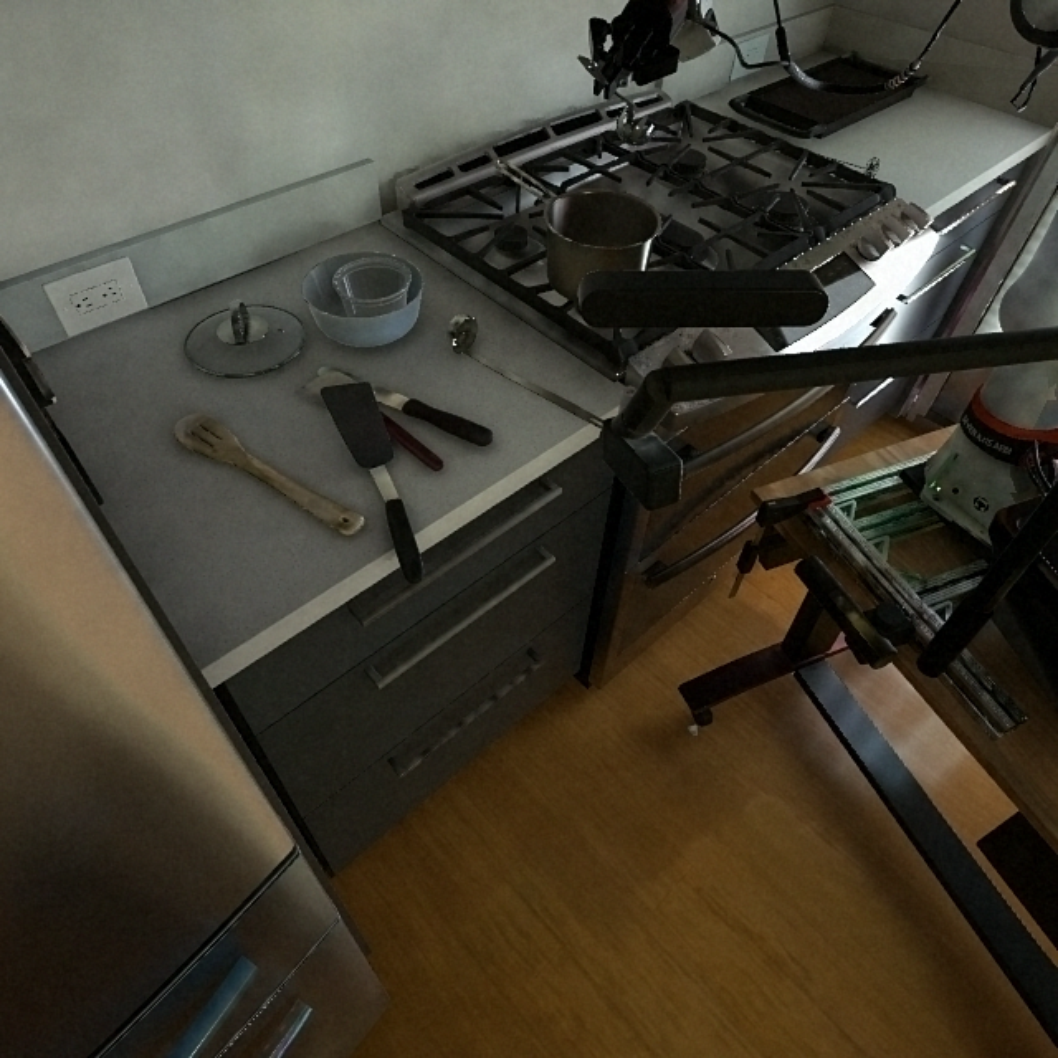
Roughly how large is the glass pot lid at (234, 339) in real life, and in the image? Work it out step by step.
True size ≈ 17.5 cm
Edges: (185, 339), (305, 339)
Size in pixels = 305 - 185 = 120 px
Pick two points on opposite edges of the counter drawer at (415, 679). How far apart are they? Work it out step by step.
True size ≈ 65.5 cm
Edges: (275, 775), (600, 555)
Size in pixels = √((600 - 275)² + (775 - 555)²) = 392 px
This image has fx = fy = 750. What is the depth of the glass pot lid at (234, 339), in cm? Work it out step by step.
Depth = focal length × true size / size in pixels = 750 × 17.5 / 120 = 109.4 cm
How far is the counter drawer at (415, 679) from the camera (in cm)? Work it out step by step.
Depth = focal length × true size / size in pixels = 750 × 65.5 / 392 = 125.3 cm
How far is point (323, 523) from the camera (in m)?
0.90
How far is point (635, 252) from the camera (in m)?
1.06
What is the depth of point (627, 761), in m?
1.66
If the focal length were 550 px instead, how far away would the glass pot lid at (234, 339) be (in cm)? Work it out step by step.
Depth = focal length × true size / size in pixels = 550 × 17.5 / 120 = 80.2 cm
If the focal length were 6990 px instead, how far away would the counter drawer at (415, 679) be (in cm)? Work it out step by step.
Depth = focal length × true size / size in pixels = 6990 × 65.5 / 392 = 1168.0 cm
